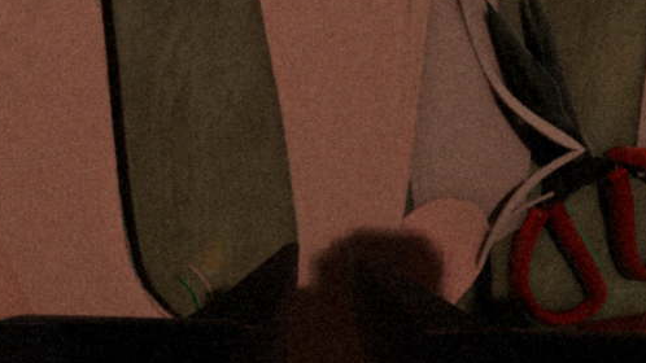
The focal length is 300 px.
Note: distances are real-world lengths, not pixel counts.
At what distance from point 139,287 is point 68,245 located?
0.132 ft

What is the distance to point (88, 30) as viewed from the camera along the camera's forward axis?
0.128 meters

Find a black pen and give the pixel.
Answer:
(487, 305)

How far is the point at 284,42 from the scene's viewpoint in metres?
0.140

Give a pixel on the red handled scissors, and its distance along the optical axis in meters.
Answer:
(553, 108), 0.162 meters

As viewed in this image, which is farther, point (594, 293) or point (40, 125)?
point (594, 293)

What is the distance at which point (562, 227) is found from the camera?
0.181 m

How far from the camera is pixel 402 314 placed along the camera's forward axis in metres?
0.060

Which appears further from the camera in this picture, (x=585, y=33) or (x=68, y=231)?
(x=585, y=33)

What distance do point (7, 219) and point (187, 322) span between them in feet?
0.578

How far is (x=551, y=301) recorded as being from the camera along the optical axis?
209mm

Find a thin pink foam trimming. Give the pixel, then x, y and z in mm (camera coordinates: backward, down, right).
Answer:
(549, 132), at (-156, -24, 112)

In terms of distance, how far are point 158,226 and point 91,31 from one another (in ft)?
0.307

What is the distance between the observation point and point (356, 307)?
0.295 feet

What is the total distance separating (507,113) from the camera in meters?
0.169

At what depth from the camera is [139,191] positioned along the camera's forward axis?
0.500 ft

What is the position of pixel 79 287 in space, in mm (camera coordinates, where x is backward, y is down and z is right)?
(-153, 56, -129)

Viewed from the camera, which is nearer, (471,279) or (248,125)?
(248,125)

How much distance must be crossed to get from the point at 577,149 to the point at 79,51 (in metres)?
0.235

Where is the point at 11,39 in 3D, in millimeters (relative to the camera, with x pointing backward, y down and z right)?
(-125, -59, -132)
